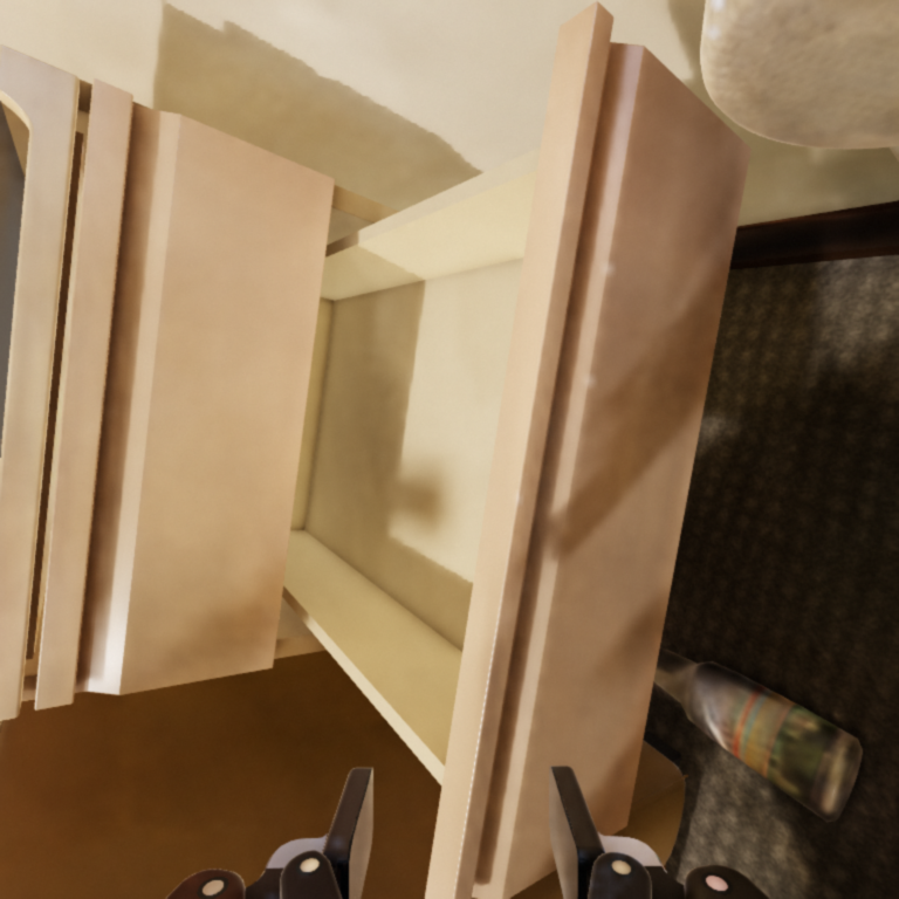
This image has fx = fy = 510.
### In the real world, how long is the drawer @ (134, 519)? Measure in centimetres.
38.3 cm

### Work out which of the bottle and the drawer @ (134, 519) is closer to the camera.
the drawer

